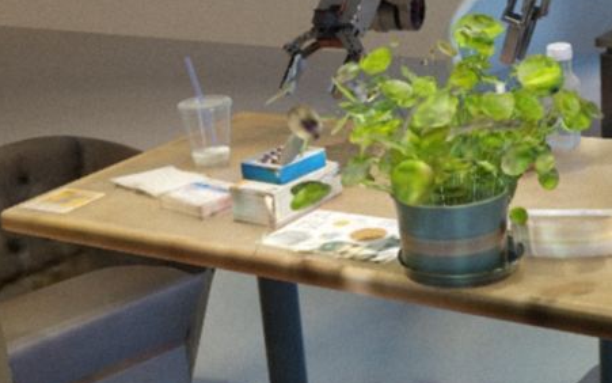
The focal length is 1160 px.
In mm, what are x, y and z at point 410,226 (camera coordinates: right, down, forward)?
(123, 41, 1366)

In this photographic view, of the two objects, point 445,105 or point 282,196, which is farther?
point 282,196

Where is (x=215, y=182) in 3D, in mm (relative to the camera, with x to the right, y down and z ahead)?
(-146, -14, 1850)

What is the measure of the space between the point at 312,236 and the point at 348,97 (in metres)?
0.277

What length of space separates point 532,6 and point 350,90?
0.360 m

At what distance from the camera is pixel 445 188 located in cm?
134.2

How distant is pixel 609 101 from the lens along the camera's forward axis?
2049mm

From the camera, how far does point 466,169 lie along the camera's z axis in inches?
51.54

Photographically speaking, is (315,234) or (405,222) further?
(315,234)

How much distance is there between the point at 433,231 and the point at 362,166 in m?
0.113

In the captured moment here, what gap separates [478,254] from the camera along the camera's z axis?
4.446 feet

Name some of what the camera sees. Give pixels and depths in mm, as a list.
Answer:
- clear drinking cup (209, 125): 1916 mm
- white printed sheet (354, 228): 1590 mm
- flat white medicine box (220, 203): 1710 mm
- green potted plant (440, 226): 1341 mm

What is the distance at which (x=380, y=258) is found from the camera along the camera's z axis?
1472mm

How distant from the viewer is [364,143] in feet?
4.367

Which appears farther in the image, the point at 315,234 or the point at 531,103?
the point at 315,234

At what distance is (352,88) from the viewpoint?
4.721 ft

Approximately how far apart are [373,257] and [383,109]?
8.14 inches

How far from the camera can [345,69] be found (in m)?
1.289
